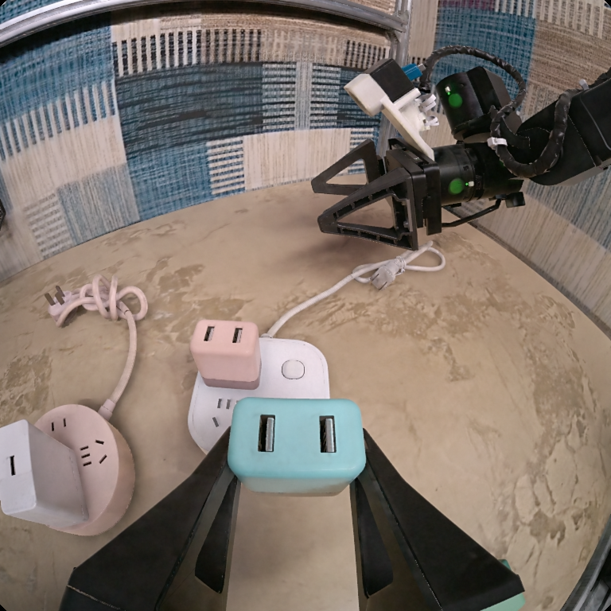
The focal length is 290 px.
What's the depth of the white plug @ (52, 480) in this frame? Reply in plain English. Measured from the camera, the white plug @ (52, 480) is 10.1 centimetres away.
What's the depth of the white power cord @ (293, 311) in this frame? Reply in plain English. Measured from the camera, the white power cord @ (293, 311) is 27.9 centimetres away.
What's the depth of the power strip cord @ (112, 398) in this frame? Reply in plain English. Measured from the camera, the power strip cord @ (112, 398) is 19.4 centimetres away.
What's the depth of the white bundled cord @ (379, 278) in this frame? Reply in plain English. Measured from the camera, the white bundled cord @ (379, 278) is 31.9 centimetres away.
